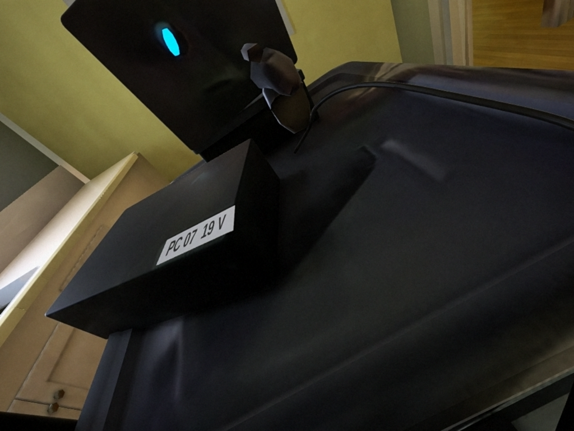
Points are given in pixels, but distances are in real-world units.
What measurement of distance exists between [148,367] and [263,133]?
0.297 metres

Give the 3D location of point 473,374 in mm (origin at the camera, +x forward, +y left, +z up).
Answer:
(95, -73, -62)

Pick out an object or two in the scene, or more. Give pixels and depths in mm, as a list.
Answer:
- small computer [223,238]: 152 mm

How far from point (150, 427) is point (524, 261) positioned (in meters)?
0.242

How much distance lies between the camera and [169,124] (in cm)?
29.1

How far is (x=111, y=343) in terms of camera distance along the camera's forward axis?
230 millimetres

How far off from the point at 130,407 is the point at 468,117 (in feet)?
1.166

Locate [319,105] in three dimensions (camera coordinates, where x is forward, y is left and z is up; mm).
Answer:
(250, -33, 114)

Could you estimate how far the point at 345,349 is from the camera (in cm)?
13.3

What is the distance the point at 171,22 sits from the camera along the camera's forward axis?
23.1 centimetres

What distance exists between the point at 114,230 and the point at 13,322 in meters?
1.102

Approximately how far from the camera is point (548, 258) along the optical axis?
109 millimetres

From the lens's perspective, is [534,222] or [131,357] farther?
[131,357]

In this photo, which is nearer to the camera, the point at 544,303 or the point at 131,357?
the point at 544,303

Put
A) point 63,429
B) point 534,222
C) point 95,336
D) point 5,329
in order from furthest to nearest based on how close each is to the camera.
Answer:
point 95,336 → point 5,329 → point 63,429 → point 534,222

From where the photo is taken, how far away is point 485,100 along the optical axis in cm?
15.2

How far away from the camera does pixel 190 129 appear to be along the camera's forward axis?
304mm

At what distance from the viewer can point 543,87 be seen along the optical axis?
177mm
